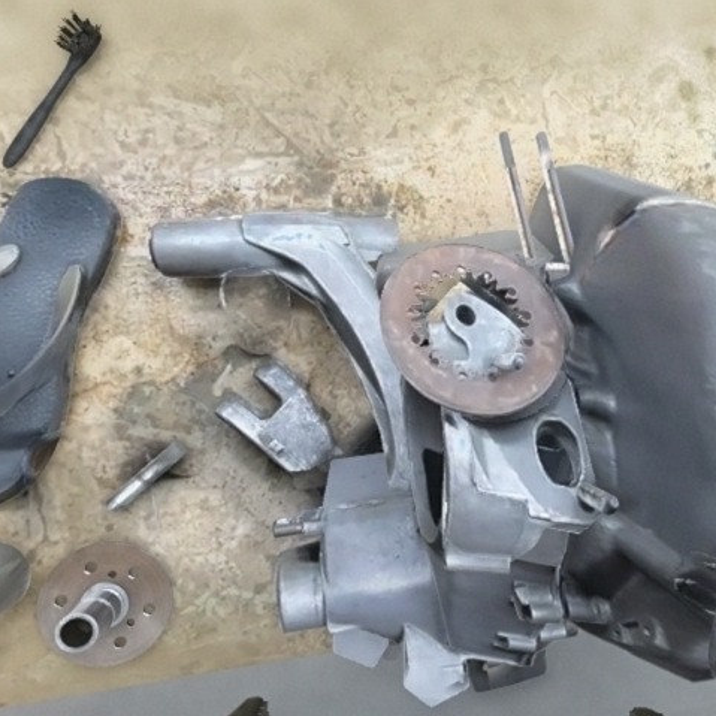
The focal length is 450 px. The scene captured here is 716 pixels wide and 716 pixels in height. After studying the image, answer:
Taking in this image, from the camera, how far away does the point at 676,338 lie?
0.164 m

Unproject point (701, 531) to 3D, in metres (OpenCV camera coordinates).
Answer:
(0.140, 0.069, 0.158)

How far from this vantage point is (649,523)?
181mm

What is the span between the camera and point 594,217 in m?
0.223

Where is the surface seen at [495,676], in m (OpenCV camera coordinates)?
(0.115, 0.252, 0.341)

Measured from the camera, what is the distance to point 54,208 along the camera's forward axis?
16.81 inches

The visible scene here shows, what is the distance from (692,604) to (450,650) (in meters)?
0.188

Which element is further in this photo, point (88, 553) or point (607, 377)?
point (88, 553)

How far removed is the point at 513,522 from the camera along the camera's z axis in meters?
0.199

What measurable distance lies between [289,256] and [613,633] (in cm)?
33.5

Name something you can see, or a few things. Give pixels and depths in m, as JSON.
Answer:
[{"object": "grey metal mechanical assembly", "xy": [465, 549], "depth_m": 0.223}, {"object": "rusty toothed disc", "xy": [432, 263], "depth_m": 0.258}, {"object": "black brush", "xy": [85, 42], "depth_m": 0.422}, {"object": "perforated metal disc", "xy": [91, 615], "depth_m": 0.392}]

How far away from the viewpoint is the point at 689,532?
6.43 inches

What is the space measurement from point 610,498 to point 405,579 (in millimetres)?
185

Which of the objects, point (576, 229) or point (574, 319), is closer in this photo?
point (574, 319)

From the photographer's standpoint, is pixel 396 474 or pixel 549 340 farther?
pixel 396 474

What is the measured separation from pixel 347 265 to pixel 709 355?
0.256 meters

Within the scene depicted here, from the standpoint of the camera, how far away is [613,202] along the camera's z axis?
210 mm

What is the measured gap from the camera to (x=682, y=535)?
6.58 inches
